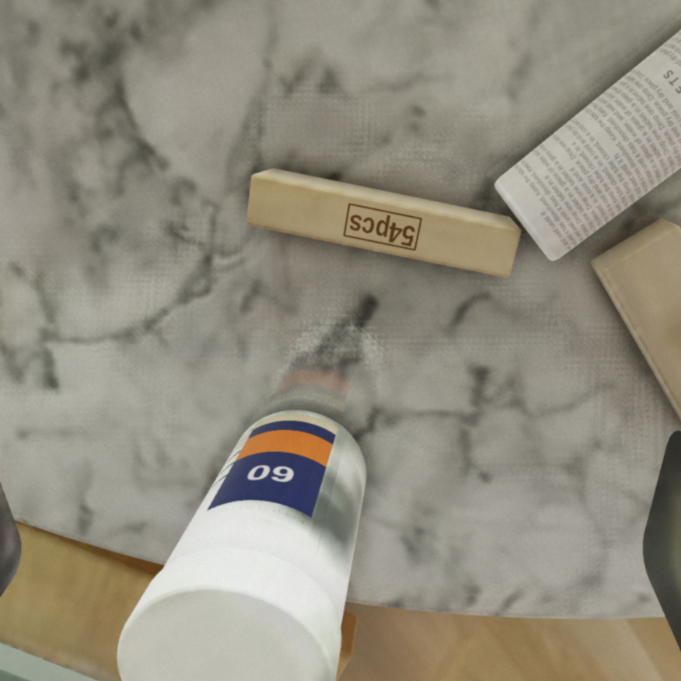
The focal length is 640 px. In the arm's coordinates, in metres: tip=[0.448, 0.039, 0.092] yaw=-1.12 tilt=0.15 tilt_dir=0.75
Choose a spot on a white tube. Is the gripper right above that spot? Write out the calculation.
White tube: pixel (570, 181)
Where the gripper would land: (389, 259)
Gap right in the picture ≈ 0.049 m
Gap up in the picture ≈ 0.026 m
Picture right, in the arm's axes = (cos(yaw), sin(yaw)) = (cos(-1.12), sin(-1.12)) = (0.436, -0.900)
Picture up, in the arm's axes = (-sin(yaw), cos(yaw)) = (0.900, 0.436)
Move = gap right × picture right + gap up × picture up = 0.049 × (0.436, -0.900) + 0.026 × (0.900, 0.436) = (0.045, -0.033) m
Goal = tip + move = (0.448, 0.039) + (0.045, -0.033) = (0.493, 0.006) m
Distance to move = √(0.045² + (-0.033)²) = 0.056 m
Lined up (within 0.02 m)? 0.056 ≥ 0.02, so no
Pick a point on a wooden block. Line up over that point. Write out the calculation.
Wooden block: pixel (670, 336)
Where the gripper would land: (389, 259)
Gap right in the picture ≈ 0.086 m
Gap up in the picture ≈ -0.020 m
Picture right, in the arm's axes = (cos(yaw), sin(yaw)) = (cos(-1.12), sin(-1.12)) = (0.436, -0.900)
Picture up, in the arm's axes = (-sin(yaw), cos(yaw)) = (0.900, 0.436)
Move = gap right × picture right + gap up × picture up = 0.086 × (0.436, -0.900) + (-0.020) × (0.900, 0.436) = (0.019, -0.086) m
Goal = tip + move = (0.448, 0.039) + (0.019, -0.086) = (0.467, -0.047) m
Distance to move = √(0.019² + (-0.086)²) = 0.088 m
Lined up before the move (within 0.02 m)? 0.088 ≥ 0.02, so no
